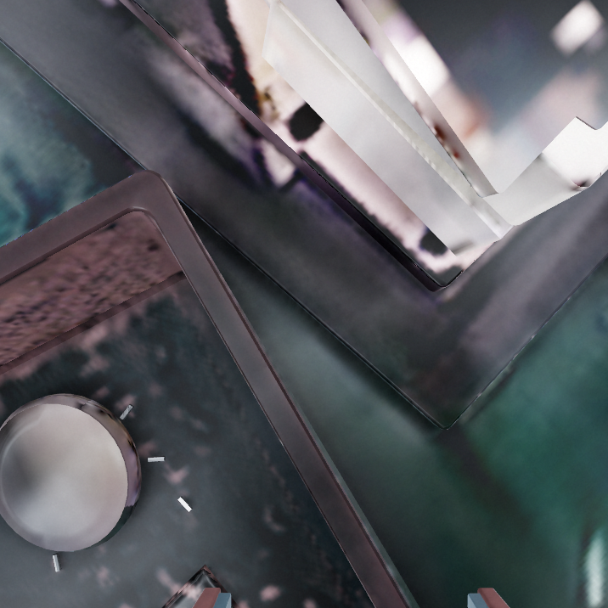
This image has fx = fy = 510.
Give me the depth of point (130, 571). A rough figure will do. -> About 7 in.
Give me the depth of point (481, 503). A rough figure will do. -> About 8 in.
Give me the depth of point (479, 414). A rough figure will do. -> About 8 in.
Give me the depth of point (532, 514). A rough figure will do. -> About 8 in.
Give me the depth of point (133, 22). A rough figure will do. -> About 8 in.
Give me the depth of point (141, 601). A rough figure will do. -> About 7 in.
